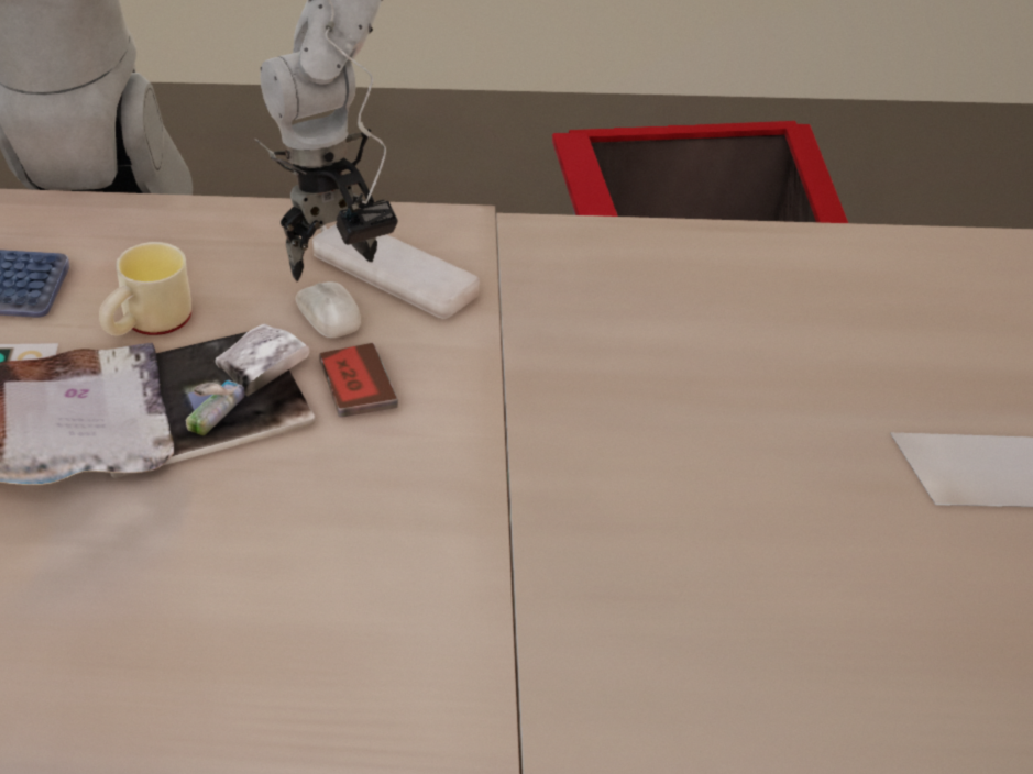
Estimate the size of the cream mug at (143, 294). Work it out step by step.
Physical size ≈ 11.9 cm
Edge pixels: (139, 244), (147, 331)
Apparent size = √((147 − 139)² + (331 − 244)²) = 87 px
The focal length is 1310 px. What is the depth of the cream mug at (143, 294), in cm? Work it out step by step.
Distance from the camera = focal length × physical size ÷ apparent size = 1310 × 11.9 ÷ 87 = 179.2 cm
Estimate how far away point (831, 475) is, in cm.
153.5
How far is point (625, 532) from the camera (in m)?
1.471
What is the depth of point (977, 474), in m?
1.530
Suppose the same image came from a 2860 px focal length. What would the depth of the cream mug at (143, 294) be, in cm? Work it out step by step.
Distance from the camera = focal length × physical size ÷ apparent size = 2860 × 11.9 ÷ 87 = 391.2 cm
